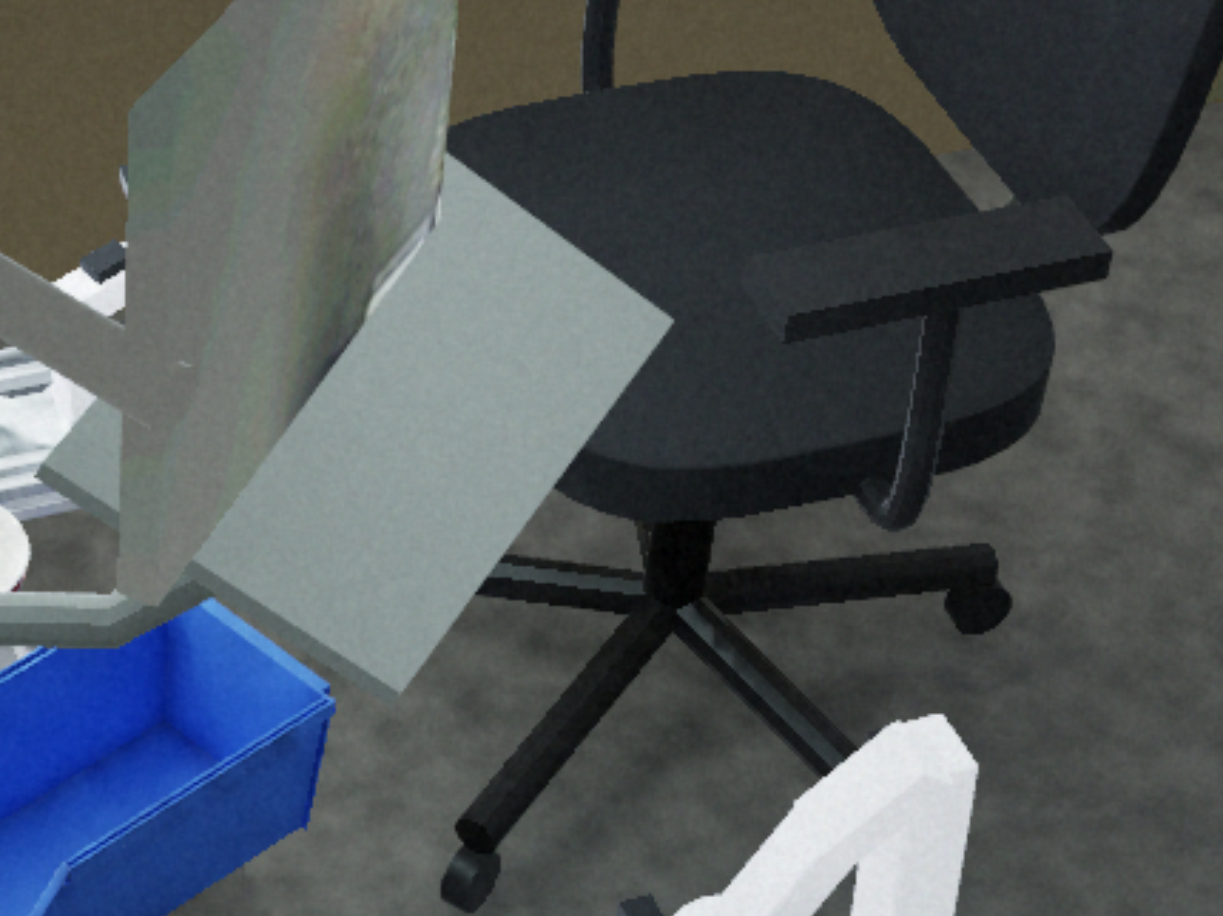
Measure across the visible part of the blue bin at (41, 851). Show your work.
Physical size ≈ 16.6 cm
Edges: (14, 661), (176, 908)
Apparent size = √((176 - 14)² + (908 - 661)²) = 295 px
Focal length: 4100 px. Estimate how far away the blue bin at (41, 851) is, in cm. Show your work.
Depth = focal length · physical size / apparent size = 4100 · 16.6 / 295 = 230.7 cm
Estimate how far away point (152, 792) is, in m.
2.379
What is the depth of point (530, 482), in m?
2.098
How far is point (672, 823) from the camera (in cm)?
347.1
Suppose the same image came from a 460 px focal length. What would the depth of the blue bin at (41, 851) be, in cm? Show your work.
Depth = focal length · physical size / apparent size = 460 · 16.6 / 295 = 25.9 cm
